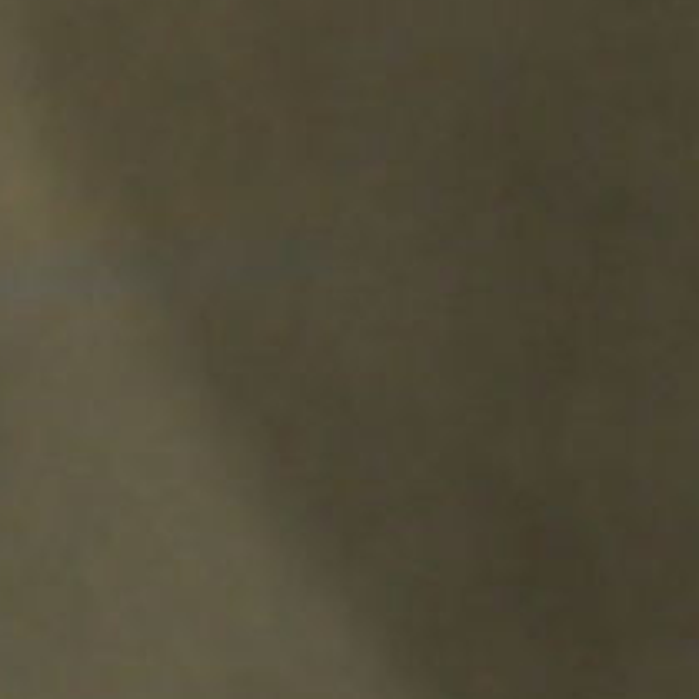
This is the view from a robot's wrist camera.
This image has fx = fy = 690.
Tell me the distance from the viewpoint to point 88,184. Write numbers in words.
five centimetres

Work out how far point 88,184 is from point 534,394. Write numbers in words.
four centimetres

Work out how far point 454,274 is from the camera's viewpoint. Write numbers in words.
four centimetres

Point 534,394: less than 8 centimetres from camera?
yes

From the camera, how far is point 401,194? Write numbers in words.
four centimetres

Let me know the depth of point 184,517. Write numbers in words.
five centimetres

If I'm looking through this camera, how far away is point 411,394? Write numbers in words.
four centimetres

